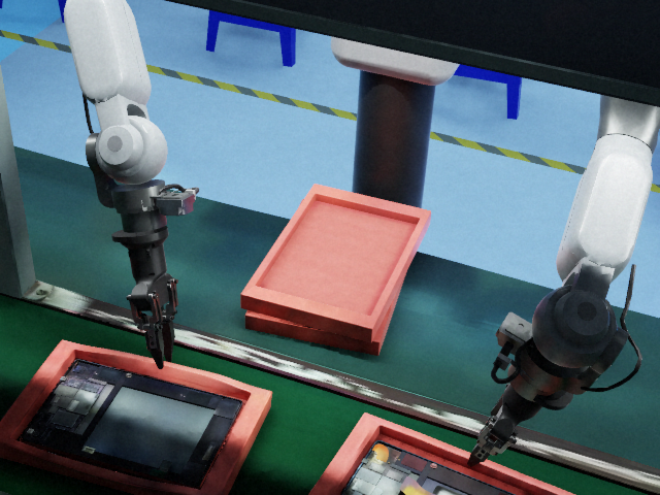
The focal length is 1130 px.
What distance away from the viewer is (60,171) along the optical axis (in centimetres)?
205.6

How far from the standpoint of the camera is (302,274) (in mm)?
1778

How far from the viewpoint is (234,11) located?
1352mm

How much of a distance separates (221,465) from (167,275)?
0.300 meters

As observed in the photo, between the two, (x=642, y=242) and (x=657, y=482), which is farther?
(x=642, y=242)

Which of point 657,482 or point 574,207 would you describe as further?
point 657,482

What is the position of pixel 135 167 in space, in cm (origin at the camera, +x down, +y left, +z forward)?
(-10.8, 26.3, 153.0)

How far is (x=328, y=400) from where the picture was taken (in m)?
1.627

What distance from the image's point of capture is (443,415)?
160.2cm

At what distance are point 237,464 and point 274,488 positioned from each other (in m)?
0.058

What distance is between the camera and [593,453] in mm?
1556

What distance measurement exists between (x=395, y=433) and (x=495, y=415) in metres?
0.149

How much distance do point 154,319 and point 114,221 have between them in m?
0.415

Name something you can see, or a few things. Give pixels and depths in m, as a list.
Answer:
- red tray (193, 377): 1.618 m
- tablet (137, 441): 1.525 m

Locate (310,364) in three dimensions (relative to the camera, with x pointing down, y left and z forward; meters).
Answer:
(0.173, 0.028, 1.674)

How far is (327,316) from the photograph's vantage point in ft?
5.504

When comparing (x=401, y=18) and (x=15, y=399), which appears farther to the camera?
(x=15, y=399)

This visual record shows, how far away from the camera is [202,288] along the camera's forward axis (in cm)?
180.9
